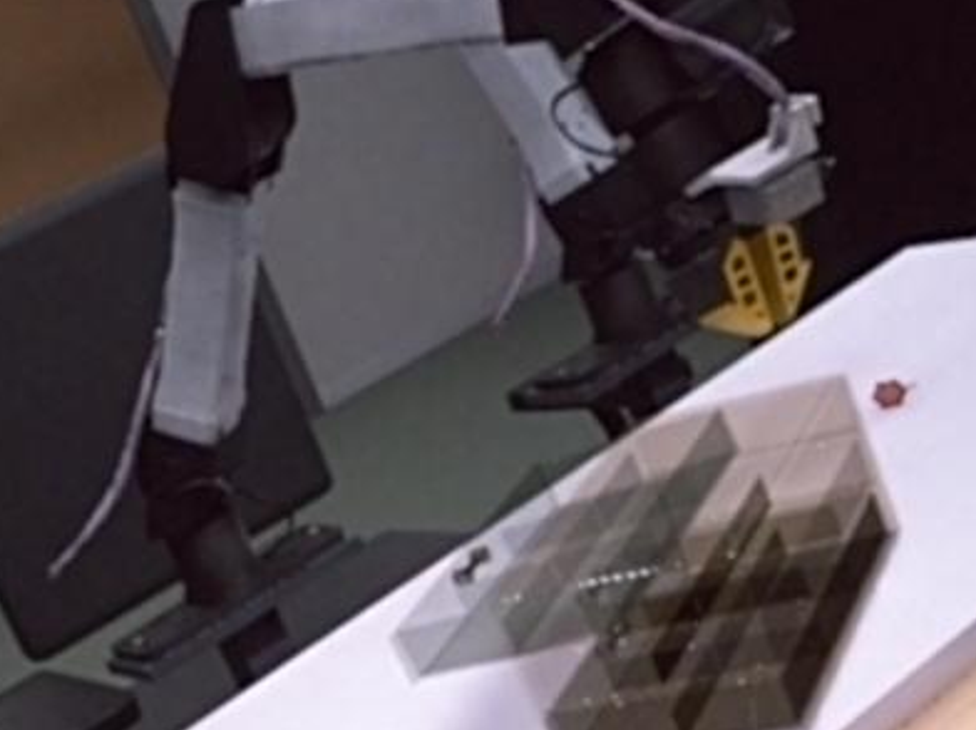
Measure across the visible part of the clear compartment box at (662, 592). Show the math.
True size ~ 29.0 cm
Endpoints: (397, 655), (898, 537)
Size in the image = sqrt((898 - 397)**2 + (655 - 537)**2) = 515 px
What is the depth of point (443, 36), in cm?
117.3
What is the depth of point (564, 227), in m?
1.583
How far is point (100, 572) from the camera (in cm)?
206.2
